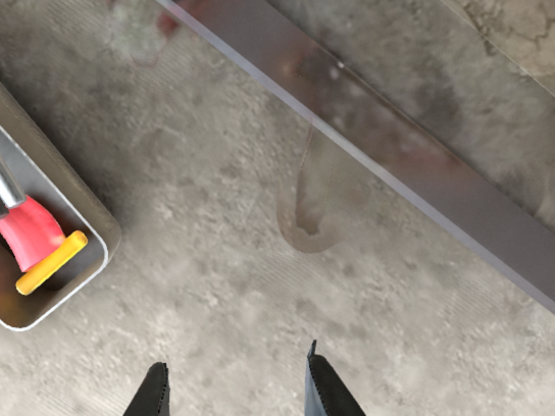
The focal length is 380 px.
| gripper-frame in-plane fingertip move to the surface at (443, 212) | right by 13.6 cm; down by 4.4 cm |
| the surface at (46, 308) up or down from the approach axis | down |
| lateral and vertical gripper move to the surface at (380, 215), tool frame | right by 9.6 cm; down by 4.7 cm |
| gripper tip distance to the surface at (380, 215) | 18.1 cm |
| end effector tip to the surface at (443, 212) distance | 20.4 cm |
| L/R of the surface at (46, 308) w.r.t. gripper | left |
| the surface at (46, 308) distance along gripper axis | 9.7 cm |
